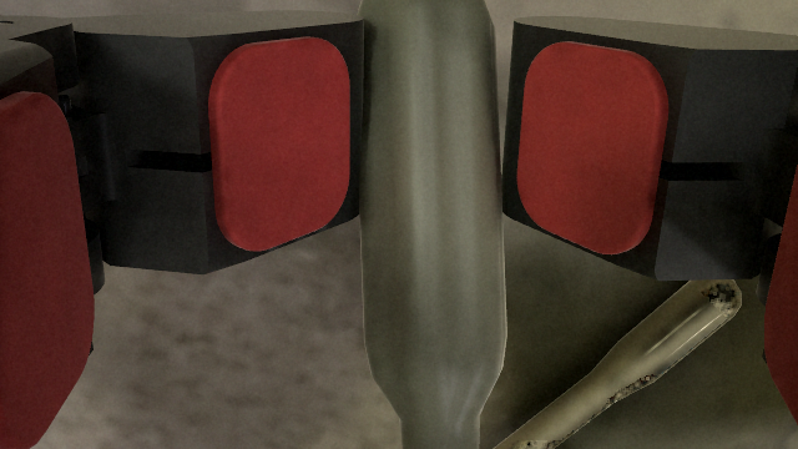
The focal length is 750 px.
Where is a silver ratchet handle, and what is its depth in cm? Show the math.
Position in the image: (636, 347)
Opposite edges: (606, 354), (636, 391)
Span in the image = √((636 - 606)² + (391 - 354)²) = 48 px
Physical span ≈ 1.6 cm
Depth = focal length × physical span / span in the image = 750 × 1.6 / 48 = 25.0 cm
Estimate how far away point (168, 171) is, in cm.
11.6
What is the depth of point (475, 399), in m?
0.142
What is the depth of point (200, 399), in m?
0.270
